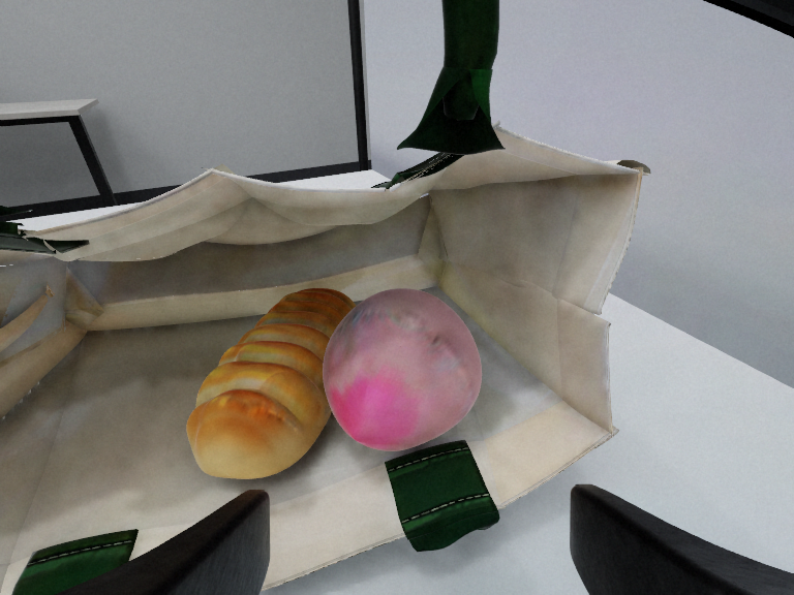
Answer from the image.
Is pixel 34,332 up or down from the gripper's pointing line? It's up in the gripper's frame.
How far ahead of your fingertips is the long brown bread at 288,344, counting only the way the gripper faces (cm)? I'd say 10.1 cm.
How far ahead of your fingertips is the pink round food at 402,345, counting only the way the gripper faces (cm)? I'd say 5.0 cm.
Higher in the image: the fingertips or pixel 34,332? Pixel 34,332 is higher in the image.
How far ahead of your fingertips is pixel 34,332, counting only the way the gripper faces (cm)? I'd say 13.0 cm.
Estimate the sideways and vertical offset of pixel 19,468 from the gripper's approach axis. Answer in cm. Move 20.0 cm to the left and 2.8 cm down.
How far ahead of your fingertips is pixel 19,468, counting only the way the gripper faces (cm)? I'd say 9.0 cm.
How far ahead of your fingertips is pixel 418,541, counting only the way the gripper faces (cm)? I'd say 4.5 cm.
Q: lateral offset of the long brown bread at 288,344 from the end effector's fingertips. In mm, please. About 65 mm to the left.
